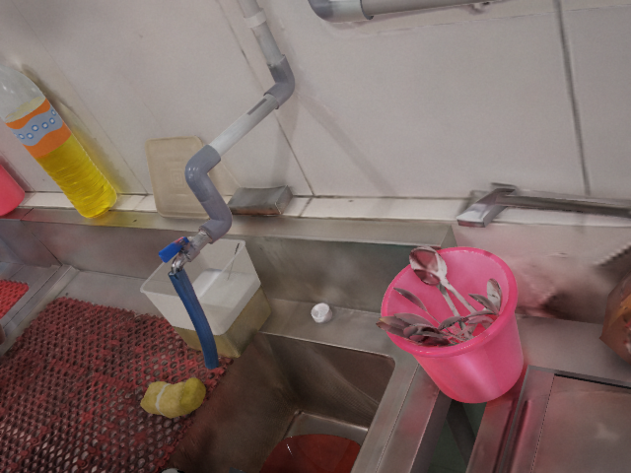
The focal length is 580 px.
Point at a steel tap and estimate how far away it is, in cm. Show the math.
Position in the image: (192, 252)
Opposite edges: (171, 264), (206, 230)
Size in the image = √((206 - 171)² + (264 - 230)²) = 49 px
True size ≈ 5.9 cm
Depth = focal length × true size / size in the image = 580 × 5.9 / 49 = 69.8 cm
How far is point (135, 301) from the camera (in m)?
1.201
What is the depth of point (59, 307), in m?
1.276
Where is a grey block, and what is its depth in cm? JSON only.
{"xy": [275, 202], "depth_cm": 90.8}
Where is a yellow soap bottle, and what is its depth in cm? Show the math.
Position in the image: (29, 119)
Opposite edges: (31, 154), (67, 126)
Size in the image = √((67 - 31)² + (154 - 126)²) = 46 px
True size ≈ 8.3 cm
Depth = focal length × true size / size in the image = 580 × 8.3 / 46 = 104.7 cm
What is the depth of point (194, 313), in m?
0.714
